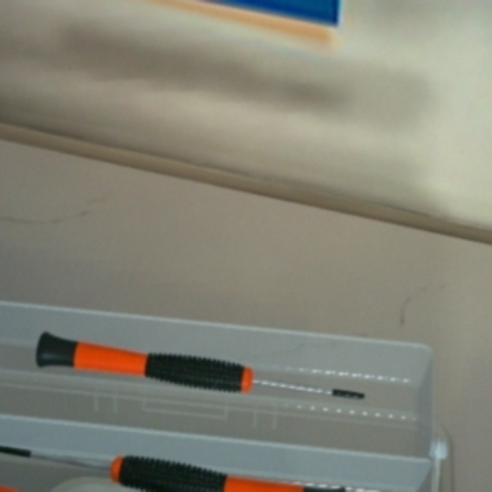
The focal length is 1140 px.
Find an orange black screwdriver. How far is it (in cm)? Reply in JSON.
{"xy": [79, 357], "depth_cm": 50.1}
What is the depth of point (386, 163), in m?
0.749
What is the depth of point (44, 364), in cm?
50.3
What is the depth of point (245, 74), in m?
0.731
